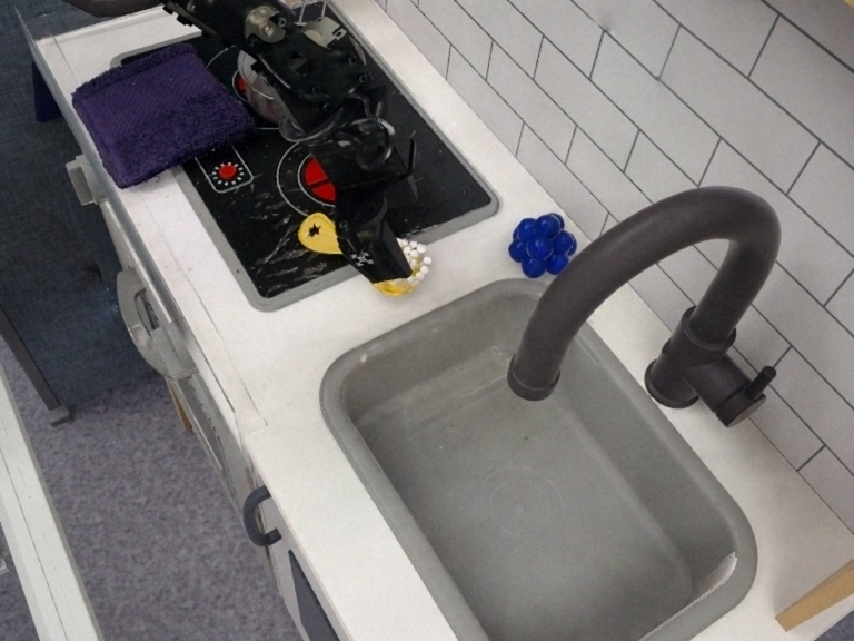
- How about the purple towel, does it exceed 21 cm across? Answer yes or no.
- No
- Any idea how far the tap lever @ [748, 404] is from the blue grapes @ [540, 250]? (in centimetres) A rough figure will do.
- That's roughly 17 cm.
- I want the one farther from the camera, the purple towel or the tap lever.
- The purple towel is further.
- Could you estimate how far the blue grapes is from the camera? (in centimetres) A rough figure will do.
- Somewhere near 55 cm.
